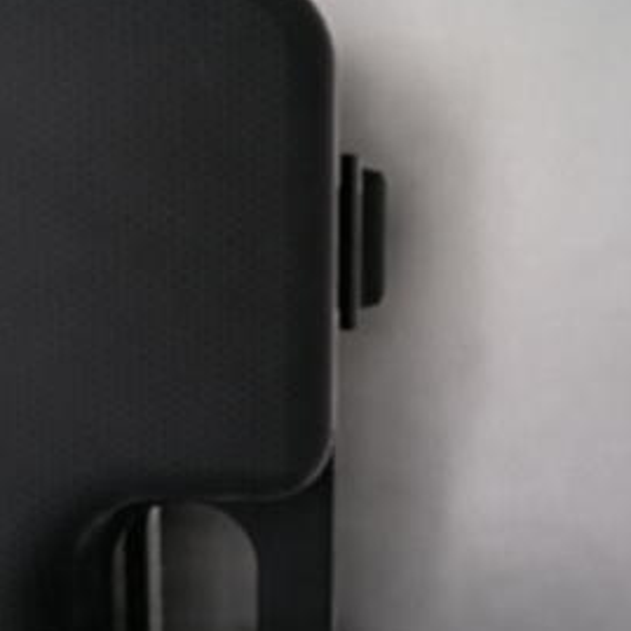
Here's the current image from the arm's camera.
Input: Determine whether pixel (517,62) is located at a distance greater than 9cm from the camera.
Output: Yep
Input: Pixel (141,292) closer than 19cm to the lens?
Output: Yep
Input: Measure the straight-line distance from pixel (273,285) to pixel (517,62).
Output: About 8.6cm
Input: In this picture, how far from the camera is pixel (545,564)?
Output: About 16.5cm
